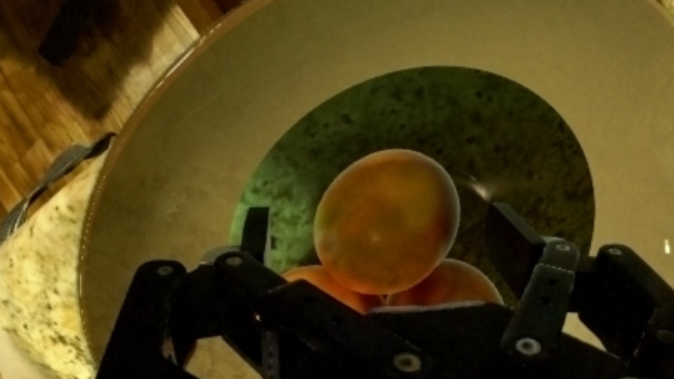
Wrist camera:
Do I correct left or right to get aligned with the spot at (70, 191)? left
What's the remaining forward stroke to the spot at (70, 191) in millimeters? about 56 millimetres
